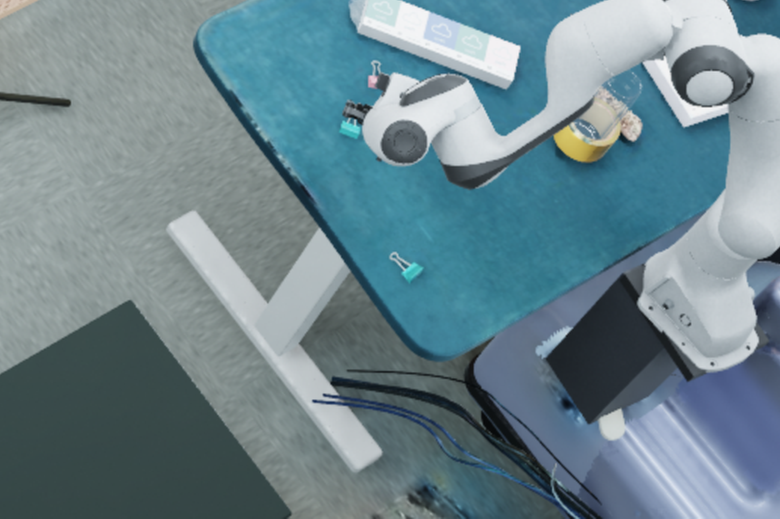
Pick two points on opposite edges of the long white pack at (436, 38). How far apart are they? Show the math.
Physical span ≈ 31.0 cm
Edges: (348, 4), (515, 69)
Span in the image = sqrt((515 - 348)^2 + (69 - 4)^2) = 179 px
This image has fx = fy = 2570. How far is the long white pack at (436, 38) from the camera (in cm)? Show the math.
Distance = focal length * physical span / span in the image = 2570 * 31.0 / 179 = 445.1 cm
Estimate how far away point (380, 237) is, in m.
4.23
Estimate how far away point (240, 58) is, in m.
4.35
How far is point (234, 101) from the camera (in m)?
4.31
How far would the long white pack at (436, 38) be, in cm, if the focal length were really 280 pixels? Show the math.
Distance = focal length * physical span / span in the image = 280 * 31.0 / 179 = 48.5 cm
